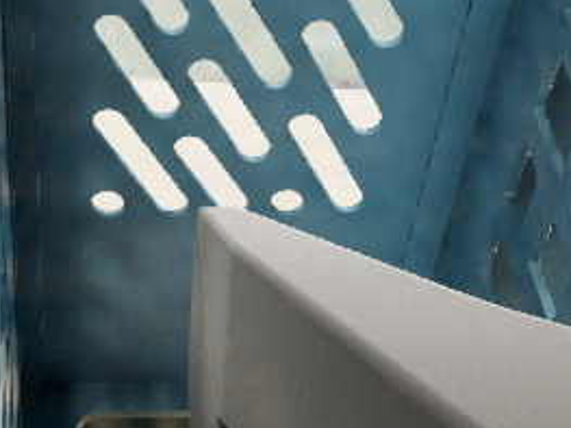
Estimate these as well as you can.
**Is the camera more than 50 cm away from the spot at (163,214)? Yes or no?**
no

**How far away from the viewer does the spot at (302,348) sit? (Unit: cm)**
4.8 cm or so.

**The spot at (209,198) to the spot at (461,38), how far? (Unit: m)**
Roughly 0.053 m in a straight line.

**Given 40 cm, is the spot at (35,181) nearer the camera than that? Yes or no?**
yes

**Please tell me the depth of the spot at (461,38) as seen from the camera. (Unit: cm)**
It's 21.1 cm away.

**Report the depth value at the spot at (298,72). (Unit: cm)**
Looks like 21.2 cm.

